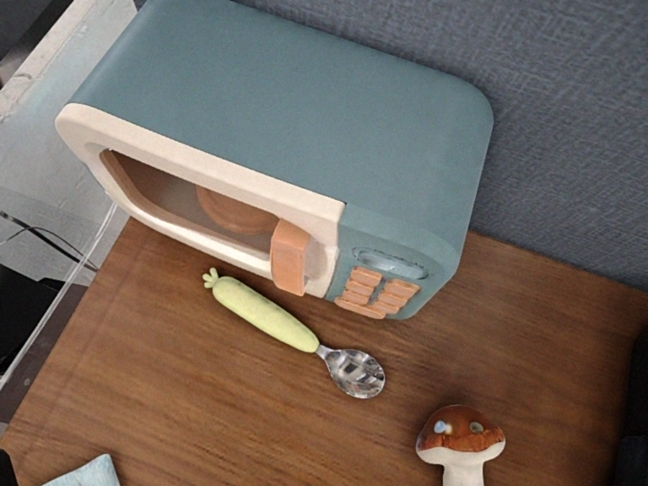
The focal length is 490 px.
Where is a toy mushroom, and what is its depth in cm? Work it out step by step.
Pixel: (473, 441)
Opposite edges: (442, 475), (478, 410)
Size in the image = sqrt((478 - 442)**2 + (475 - 410)**2) = 74 px
Physical size ~ 4.9 cm
Depth = focal length * physical size / size in the image = 490 * 4.9 / 74 = 32.4 cm
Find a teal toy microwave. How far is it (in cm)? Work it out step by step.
Pixel: (199, 166)
Opposite edges: (80, 85), (470, 217)
Size in the image = sqrt((470 - 80)**2 + (217 - 85)**2) = 412 px
Physical size ~ 21.4 cm
Depth = focal length * physical size / size in the image = 490 * 21.4 / 412 = 25.5 cm
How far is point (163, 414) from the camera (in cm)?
33.8
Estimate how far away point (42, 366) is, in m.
0.35
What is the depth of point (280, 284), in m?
0.31
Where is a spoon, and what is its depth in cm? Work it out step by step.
Pixel: (349, 372)
Opposite edges: (208, 274), (381, 389)
Size in the image = sqrt((381 - 208)**2 + (389 - 274)**2) = 208 px
Physical size ~ 15.2 cm
Depth = focal length * physical size / size in the image = 490 * 15.2 / 208 = 35.8 cm
